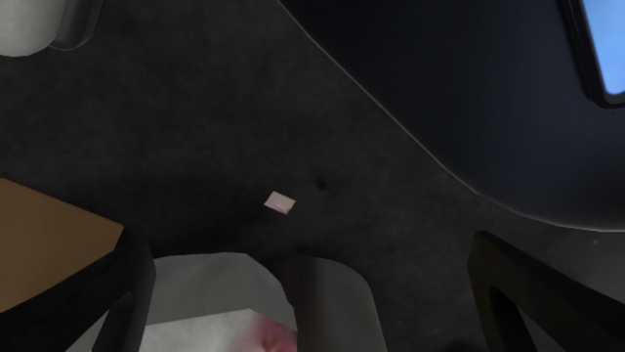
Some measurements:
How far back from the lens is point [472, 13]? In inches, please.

7.2 in

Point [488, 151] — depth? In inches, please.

8.8 in

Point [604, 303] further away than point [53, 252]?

No

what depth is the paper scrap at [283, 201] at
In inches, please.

28.6 in

